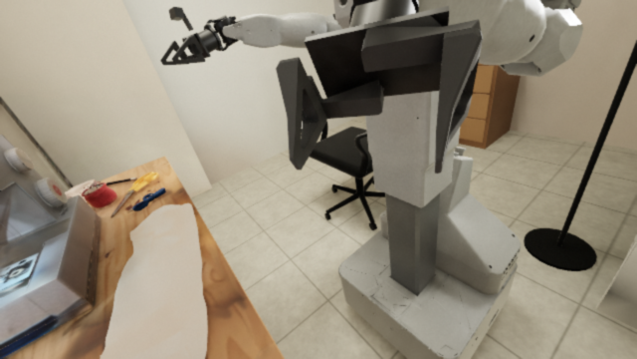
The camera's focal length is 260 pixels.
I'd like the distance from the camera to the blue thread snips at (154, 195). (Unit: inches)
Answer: 30.9
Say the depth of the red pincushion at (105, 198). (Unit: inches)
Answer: 31.7
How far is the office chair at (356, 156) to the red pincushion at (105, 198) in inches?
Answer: 43.4
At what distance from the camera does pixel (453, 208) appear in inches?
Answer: 36.4
